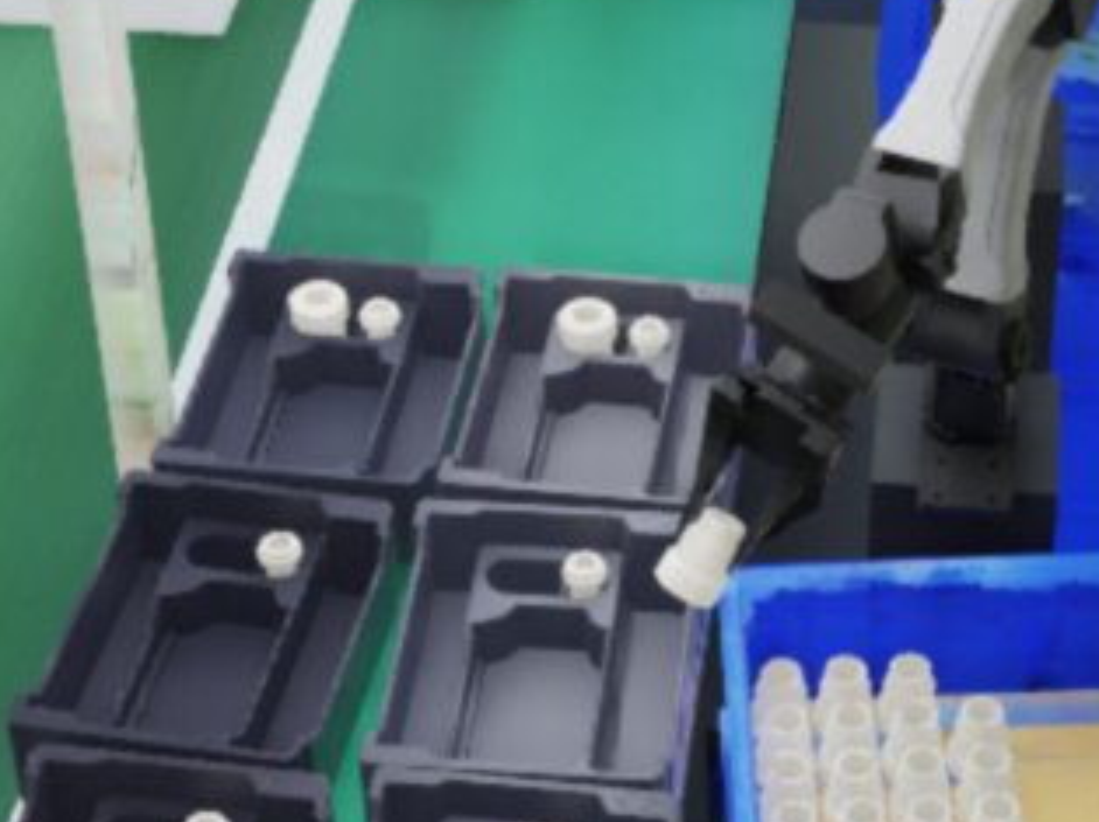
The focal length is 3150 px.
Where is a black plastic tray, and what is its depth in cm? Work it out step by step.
Position in the image: (190, 571)
Edge pixels: (59, 633), (374, 672)
Size in the image = sqrt((374 - 59)**2 + (672 - 633)**2) = 317 px
Physical size ~ 21.5 cm
Depth = focal length * physical size / size in the image = 3150 * 21.5 / 317 = 213.6 cm
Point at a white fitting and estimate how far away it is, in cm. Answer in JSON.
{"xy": [694, 575], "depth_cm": 202.4}
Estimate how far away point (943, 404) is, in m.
2.371
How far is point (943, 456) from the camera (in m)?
2.369
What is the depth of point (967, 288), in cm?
228.8
